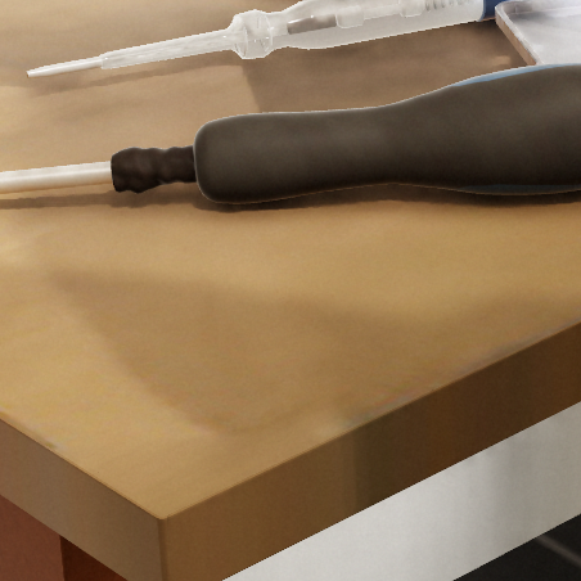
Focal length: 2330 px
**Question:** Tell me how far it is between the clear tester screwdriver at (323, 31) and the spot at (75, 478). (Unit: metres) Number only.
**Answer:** 0.20

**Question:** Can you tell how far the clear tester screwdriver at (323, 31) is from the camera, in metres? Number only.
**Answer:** 0.58

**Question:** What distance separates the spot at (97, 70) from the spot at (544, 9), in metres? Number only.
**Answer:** 0.11

